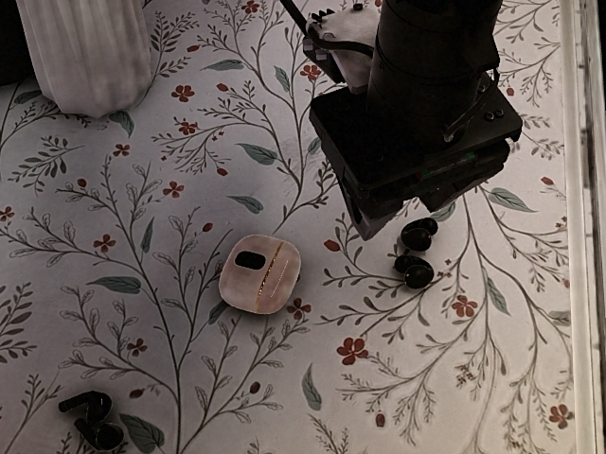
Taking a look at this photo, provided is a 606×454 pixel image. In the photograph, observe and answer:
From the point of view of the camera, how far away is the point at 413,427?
2.218ft

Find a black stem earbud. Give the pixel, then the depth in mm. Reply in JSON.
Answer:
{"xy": [103, 403], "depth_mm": 679}

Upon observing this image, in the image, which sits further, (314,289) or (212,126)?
(212,126)

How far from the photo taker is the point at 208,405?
0.69 metres

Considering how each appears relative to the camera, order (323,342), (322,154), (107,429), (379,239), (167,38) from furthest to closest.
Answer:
(167,38) → (322,154) → (379,239) → (323,342) → (107,429)

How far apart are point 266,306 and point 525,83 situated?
0.28 meters

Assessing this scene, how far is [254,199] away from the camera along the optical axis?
0.79 metres

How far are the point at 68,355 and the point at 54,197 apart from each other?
0.430ft

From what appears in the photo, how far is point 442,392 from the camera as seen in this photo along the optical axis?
69.0 centimetres

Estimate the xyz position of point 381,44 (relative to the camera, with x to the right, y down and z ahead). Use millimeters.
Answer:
(39, -90, 574)

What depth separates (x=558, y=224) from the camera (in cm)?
76.6

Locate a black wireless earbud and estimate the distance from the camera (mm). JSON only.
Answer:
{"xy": [419, 235], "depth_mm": 744}

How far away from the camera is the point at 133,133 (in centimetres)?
83.1

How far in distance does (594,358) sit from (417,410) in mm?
129

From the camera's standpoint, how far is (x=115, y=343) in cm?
72.0

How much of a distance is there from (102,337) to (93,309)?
0.02 m

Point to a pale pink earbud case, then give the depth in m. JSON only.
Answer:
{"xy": [253, 262], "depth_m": 0.726}

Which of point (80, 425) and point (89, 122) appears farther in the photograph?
point (89, 122)

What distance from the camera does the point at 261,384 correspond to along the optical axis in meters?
0.70

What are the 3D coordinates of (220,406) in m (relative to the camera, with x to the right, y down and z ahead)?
(-0.049, 0.107, 0.689)
